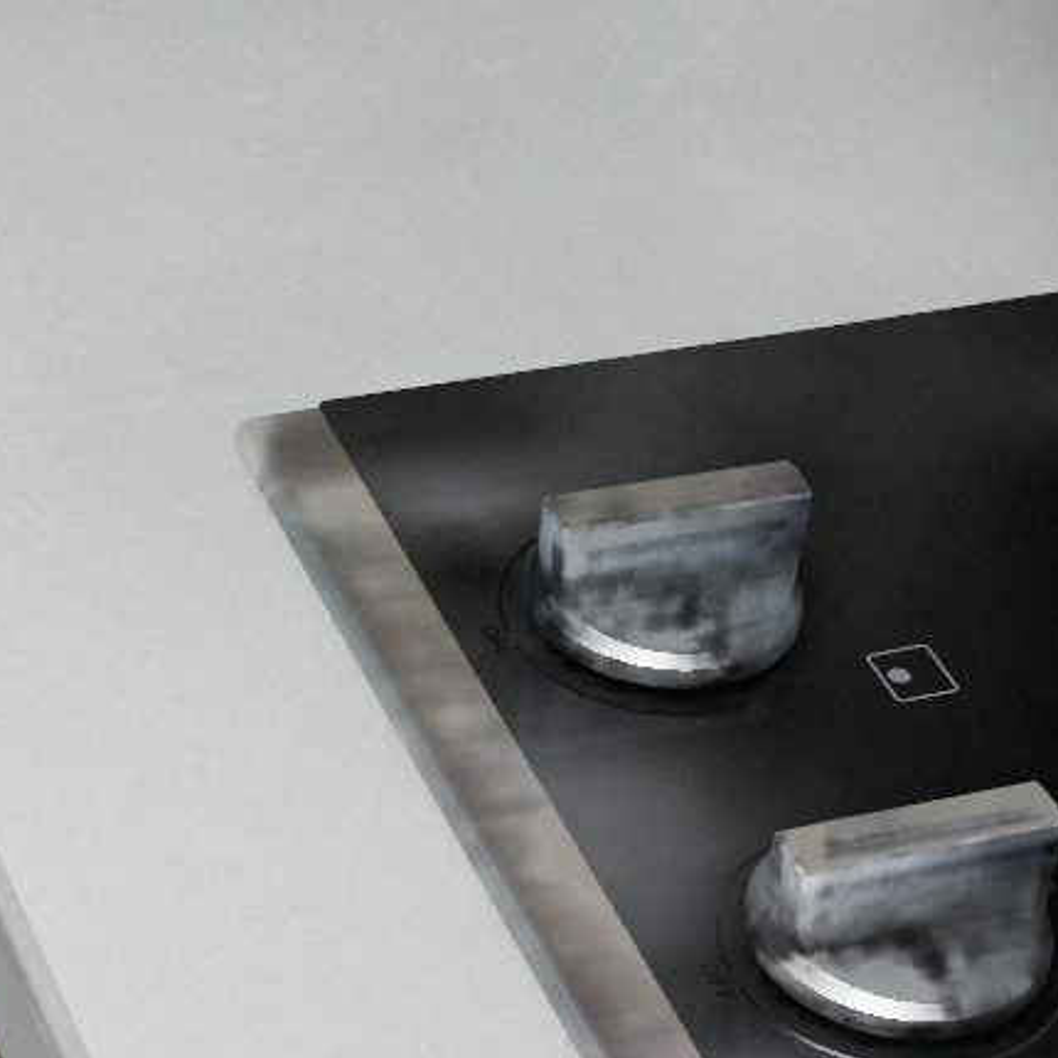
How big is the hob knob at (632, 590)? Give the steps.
True size ≈ 4.1 cm
Edges: (526, 606), (796, 566)
Size in the image = sqrt((796 - 526)^2 + (606 - 566)^2) = 273 px
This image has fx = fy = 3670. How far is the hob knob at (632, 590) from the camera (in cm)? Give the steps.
Distance = focal length * true size / size in the image = 3670 * 4.1 / 273 = 55.1 cm
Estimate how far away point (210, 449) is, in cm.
58.6
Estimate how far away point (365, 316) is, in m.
0.61
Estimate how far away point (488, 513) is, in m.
0.57
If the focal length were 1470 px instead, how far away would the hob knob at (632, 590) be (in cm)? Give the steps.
Distance = focal length * true size / size in the image = 1470 * 4.1 / 273 = 22.1 cm
